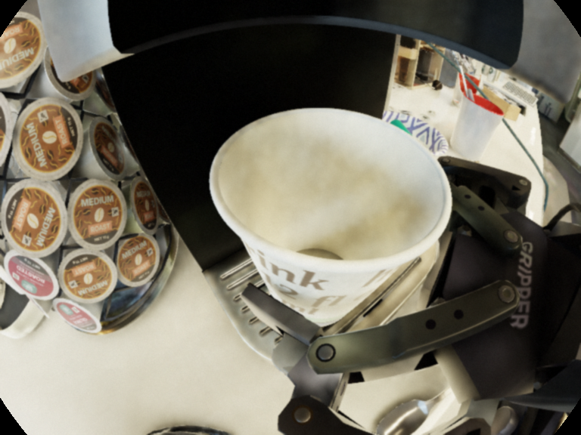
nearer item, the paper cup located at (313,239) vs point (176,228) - Point (176,228).
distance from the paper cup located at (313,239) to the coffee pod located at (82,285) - 18.4 cm.
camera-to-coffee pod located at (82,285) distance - 12.2 cm.
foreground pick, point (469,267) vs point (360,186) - Point (469,267).
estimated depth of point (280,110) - 13.2 cm.
